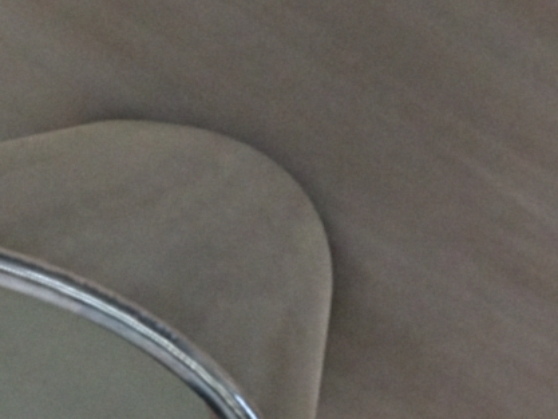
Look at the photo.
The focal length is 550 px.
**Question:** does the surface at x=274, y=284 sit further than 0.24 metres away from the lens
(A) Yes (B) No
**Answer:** (B) No

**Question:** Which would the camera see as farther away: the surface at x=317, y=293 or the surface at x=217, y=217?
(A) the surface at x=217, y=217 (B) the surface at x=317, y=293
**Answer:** (B) the surface at x=317, y=293

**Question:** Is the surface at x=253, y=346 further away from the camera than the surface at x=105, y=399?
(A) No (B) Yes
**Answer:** (A) No

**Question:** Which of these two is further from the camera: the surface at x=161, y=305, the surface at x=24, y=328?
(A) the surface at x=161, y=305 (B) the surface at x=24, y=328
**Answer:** (B) the surface at x=24, y=328

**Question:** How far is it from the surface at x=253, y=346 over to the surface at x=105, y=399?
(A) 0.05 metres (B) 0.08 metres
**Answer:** (A) 0.05 metres

